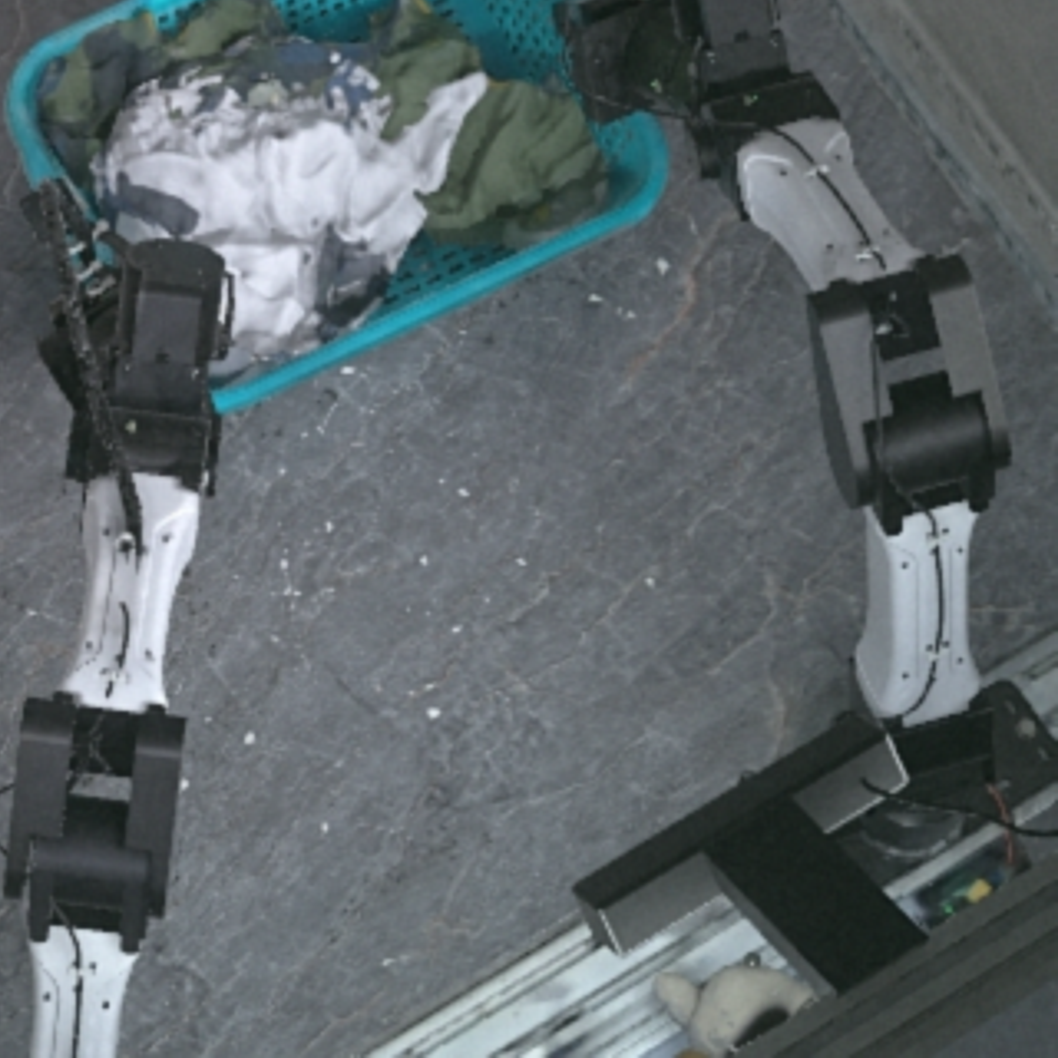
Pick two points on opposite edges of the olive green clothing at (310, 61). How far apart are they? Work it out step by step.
Real size ~ 27.6 cm
Edge pixels: (37, 110), (462, 34)
Size in pixels = sqrt((462 - 37)**2 + (110 - 34)**2) = 432 px
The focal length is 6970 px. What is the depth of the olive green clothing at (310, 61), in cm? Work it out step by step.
Distance from the camera = focal length * real size / size in pixels = 6970 * 27.6 / 432 = 445.3 cm
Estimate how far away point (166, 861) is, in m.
3.860
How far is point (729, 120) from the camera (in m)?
4.057
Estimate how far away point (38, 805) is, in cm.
385.6
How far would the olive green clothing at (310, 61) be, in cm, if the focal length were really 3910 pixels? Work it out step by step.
Distance from the camera = focal length * real size / size in pixels = 3910 * 27.6 / 432 = 249.8 cm
